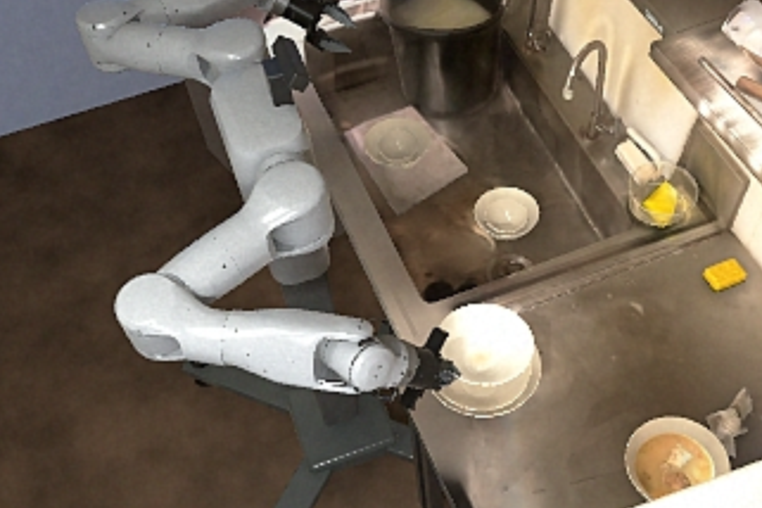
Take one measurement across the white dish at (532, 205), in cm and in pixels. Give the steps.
Actual size ~ 14.8 cm
Opposite edges: (474, 213), (538, 213)
Size in the image = 538 - 474 = 64 px
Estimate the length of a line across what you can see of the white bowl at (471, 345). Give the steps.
Actual size ~ 15.4 cm
Opposite edges: (486, 304), (486, 386)
Size in the image = 386 - 304 = 82 px
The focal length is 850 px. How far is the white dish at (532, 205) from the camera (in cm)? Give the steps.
Distance from the camera = focal length * actual size / size in the image = 850 * 14.8 / 64 = 196.6 cm
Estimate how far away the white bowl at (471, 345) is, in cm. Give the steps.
Distance from the camera = focal length * actual size / size in the image = 850 * 15.4 / 82 = 159.6 cm
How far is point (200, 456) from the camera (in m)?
2.509
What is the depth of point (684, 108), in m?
1.736
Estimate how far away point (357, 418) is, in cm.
239.0
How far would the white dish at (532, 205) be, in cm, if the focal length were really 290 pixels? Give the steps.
Distance from the camera = focal length * actual size / size in the image = 290 * 14.8 / 64 = 67.1 cm
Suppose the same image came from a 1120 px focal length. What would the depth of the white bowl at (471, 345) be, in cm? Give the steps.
Distance from the camera = focal length * actual size / size in the image = 1120 * 15.4 / 82 = 210.3 cm
